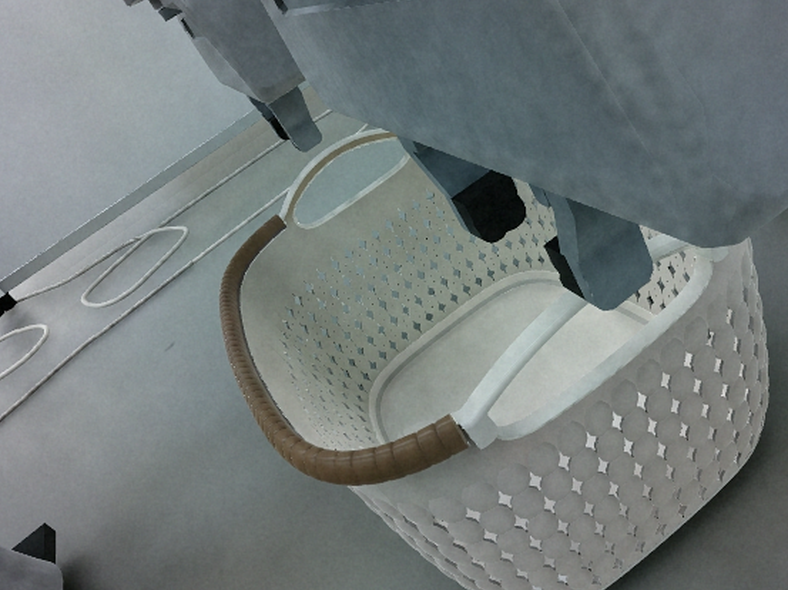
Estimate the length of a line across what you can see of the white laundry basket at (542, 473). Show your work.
Actual size ≈ 28.4 cm
Edge pixels: (219, 302), (749, 458)
Size in the image = √((749 - 219)² + (458 - 302)²) = 552 px
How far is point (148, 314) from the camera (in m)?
0.90
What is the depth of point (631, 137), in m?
0.08
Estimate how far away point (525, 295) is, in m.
0.50
